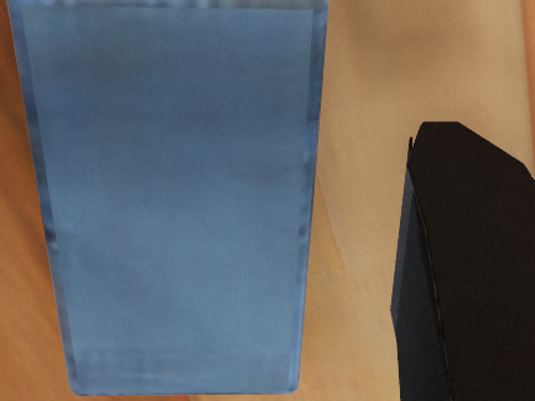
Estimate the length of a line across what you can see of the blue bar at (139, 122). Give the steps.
True size ≈ 2.8 cm
Endpoints: (26, 122), (319, 122)
Size in the image = 319 - 26 = 293 px
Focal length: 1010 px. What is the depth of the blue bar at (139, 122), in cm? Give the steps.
Depth = focal length × true size / size in the image = 1010 × 2.8 / 293 = 9.7 cm
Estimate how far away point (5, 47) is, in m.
0.128
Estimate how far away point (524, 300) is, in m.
0.084
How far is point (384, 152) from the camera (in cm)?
14.1
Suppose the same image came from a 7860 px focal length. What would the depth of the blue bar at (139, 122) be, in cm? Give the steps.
Depth = focal length × true size / size in the image = 7860 × 2.8 / 293 = 75.1 cm
